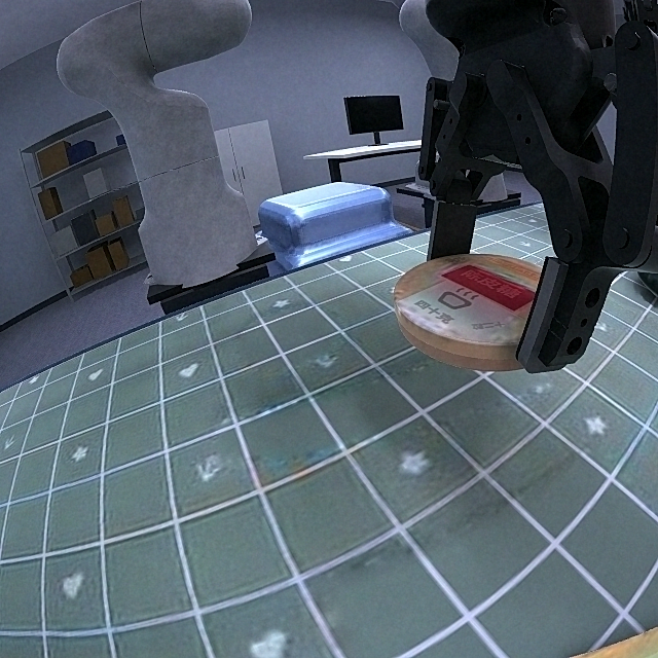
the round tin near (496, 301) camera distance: 12 cm
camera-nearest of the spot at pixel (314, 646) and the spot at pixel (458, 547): The spot at pixel (314, 646)
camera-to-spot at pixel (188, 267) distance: 37 cm
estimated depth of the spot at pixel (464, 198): 15 cm
